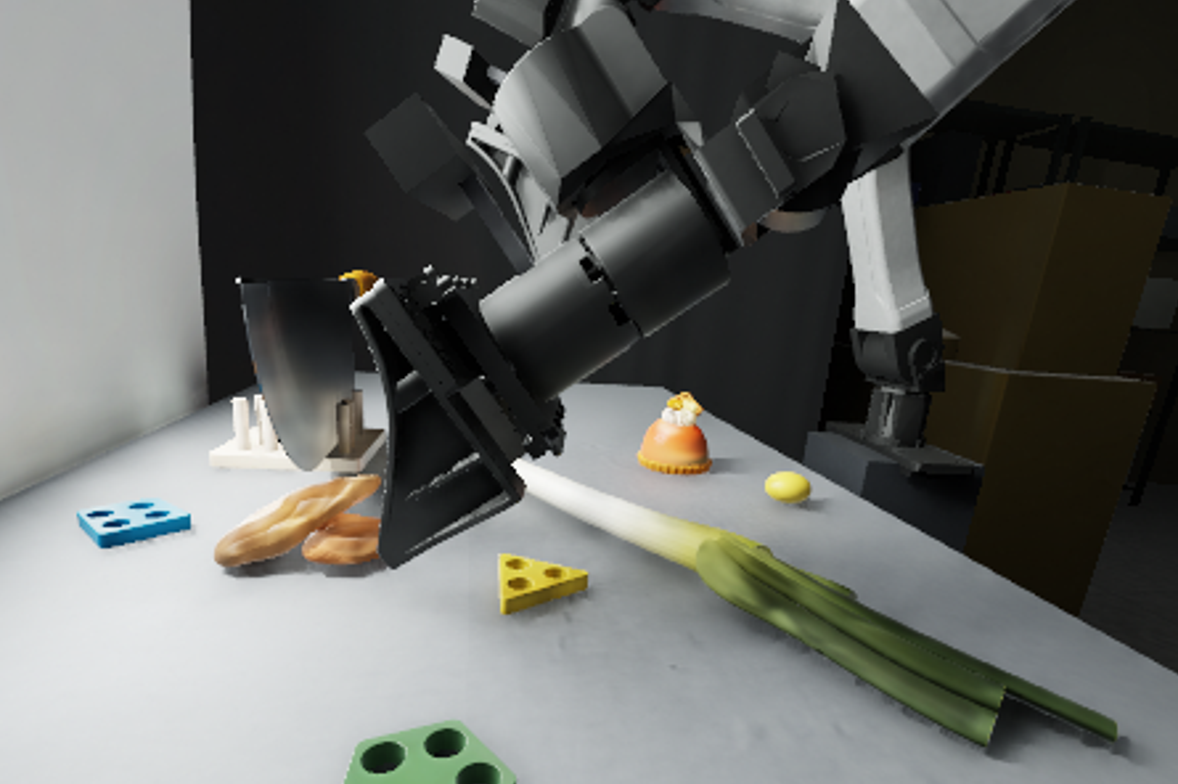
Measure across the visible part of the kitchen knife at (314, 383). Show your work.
True size ≈ 13.1 cm
Edges: (308, 278), (320, 463)
Apparent size = sqrt((320 - 308)^2 + (463 - 278)^2) = 185 px
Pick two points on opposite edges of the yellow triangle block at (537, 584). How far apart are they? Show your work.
True size ≈ 4.5 cm
Edges: (500, 584), (587, 584)
Apparent size = 587 - 500 = 87 px
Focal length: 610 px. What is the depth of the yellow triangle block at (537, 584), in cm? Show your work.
Distance = focal length * true size / apparent size = 610 * 4.5 / 87 = 31.6 cm
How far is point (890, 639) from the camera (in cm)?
24.9
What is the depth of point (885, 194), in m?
0.590
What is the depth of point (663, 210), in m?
0.255
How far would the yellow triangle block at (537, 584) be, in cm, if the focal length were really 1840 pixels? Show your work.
Distance = focal length * true size / apparent size = 1840 * 4.5 / 87 = 95.2 cm
